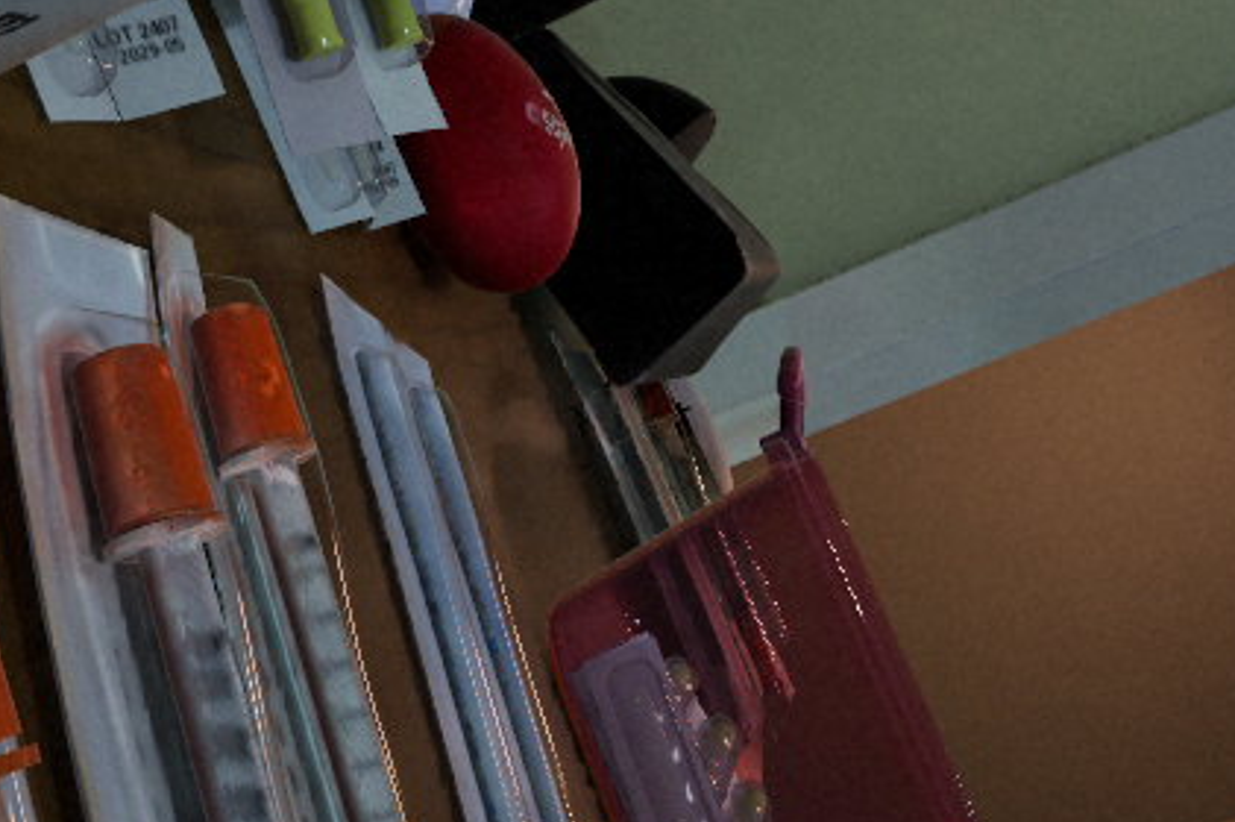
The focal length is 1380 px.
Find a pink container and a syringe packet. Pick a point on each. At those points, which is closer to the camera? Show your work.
Pink container: pixel (755, 664), depth ≈ 28.0 cm
Syringe packet: pixel (180, 820), depth ≈ 12.8 cm
Depths: 12.8 < 28.0
Answer: syringe packet
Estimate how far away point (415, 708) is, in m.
0.215
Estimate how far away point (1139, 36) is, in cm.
99.3
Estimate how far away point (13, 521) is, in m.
0.134
